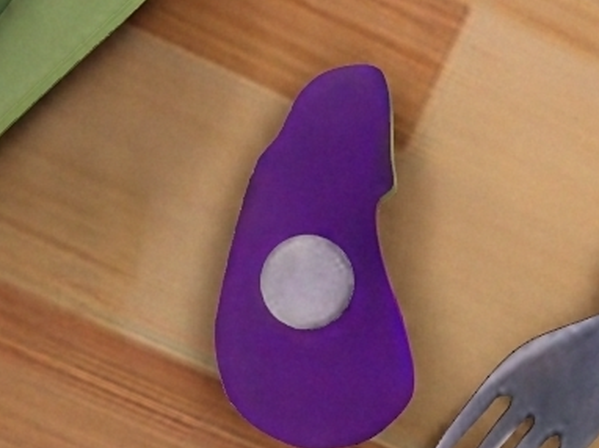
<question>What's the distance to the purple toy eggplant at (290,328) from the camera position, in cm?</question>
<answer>12.0 centimeters</answer>
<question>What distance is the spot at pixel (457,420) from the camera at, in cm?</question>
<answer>13.2 centimeters</answer>
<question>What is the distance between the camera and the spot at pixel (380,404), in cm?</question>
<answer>11.5 centimeters</answer>
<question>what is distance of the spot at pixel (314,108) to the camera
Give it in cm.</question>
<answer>12.4 centimeters</answer>
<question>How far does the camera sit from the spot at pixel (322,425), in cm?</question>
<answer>11.7 centimeters</answer>
